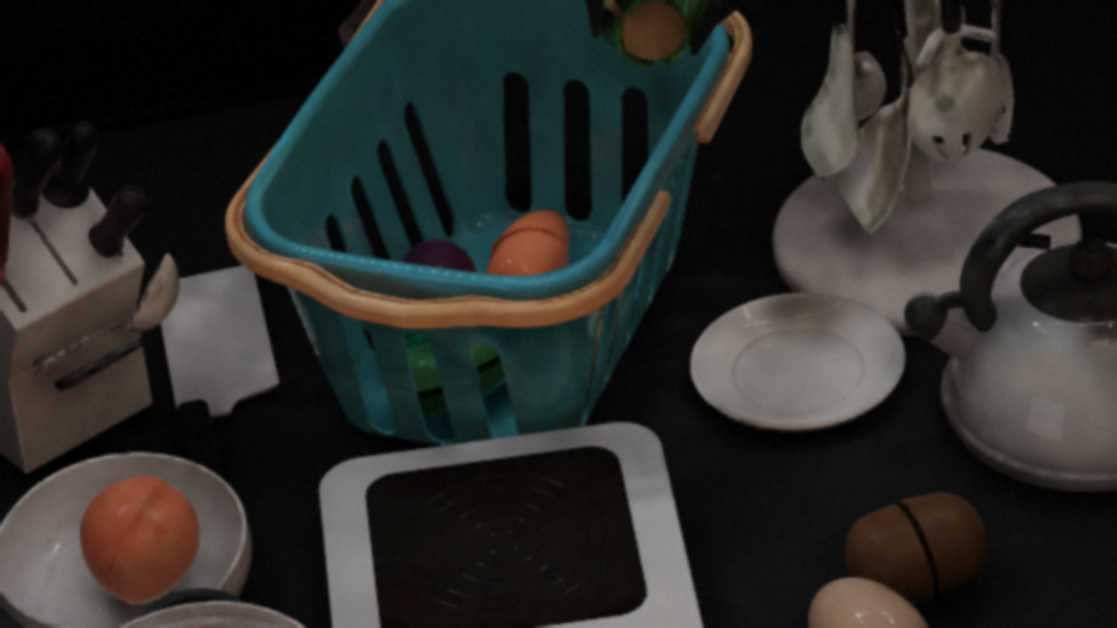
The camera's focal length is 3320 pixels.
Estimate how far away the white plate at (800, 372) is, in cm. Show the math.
Real size ≈ 10.0 cm
Edges: (689, 362), (905, 362)
Apparent size = 905 - 689 = 216 px
Depth = focal length × real size / apparent size = 3320 × 10.0 / 216 = 153.7 cm
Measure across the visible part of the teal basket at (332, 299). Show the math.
Real size ≈ 18.7 cm
Edges: (312, 92), (661, 280)
Apparent size = √((661 - 312)² + (280 - 92)²) = 396 px
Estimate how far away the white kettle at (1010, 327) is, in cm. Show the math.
Real size ≈ 12.2 cm
Edges: (1010, 204), (1010, 476)
Apparent size = 476 - 204 = 272 px
Depth = focal length × real size / apparent size = 3320 × 12.2 / 272 = 148.9 cm
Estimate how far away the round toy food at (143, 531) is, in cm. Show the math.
Real size ≈ 5.3 cm
Edges: (95, 580), (182, 493)
Apparent size = √((182 - 95)² + (580 - 493)²) = 123 px
Depth = focal length × real size / apparent size = 3320 × 5.3 / 123 = 143.1 cm
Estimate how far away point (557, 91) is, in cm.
162.0
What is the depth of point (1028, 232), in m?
1.446
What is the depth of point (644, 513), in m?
1.433
